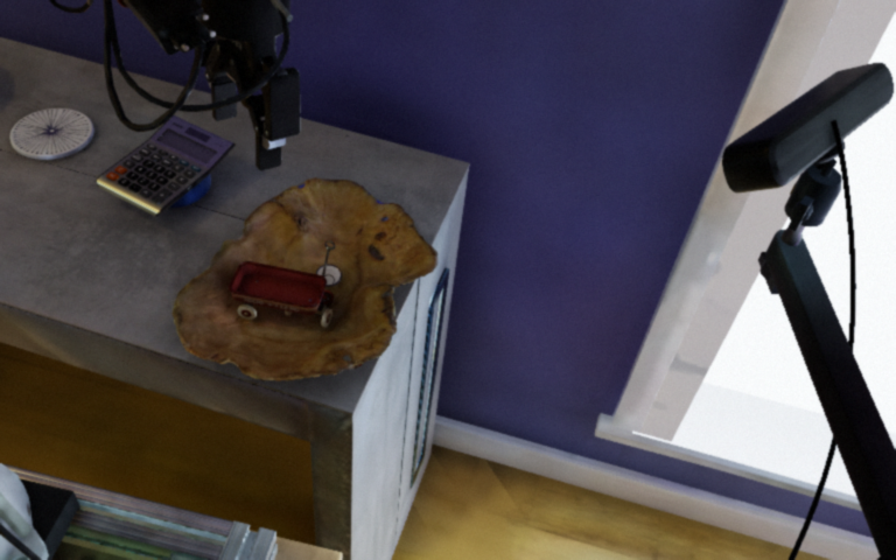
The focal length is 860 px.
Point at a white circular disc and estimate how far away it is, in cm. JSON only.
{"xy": [53, 130], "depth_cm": 114.5}
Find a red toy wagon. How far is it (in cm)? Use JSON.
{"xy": [245, 279], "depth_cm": 95.5}
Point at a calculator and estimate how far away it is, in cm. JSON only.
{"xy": [166, 153], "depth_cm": 108.2}
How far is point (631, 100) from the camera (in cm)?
110.0
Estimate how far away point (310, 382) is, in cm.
91.4
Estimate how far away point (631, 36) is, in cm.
103.8
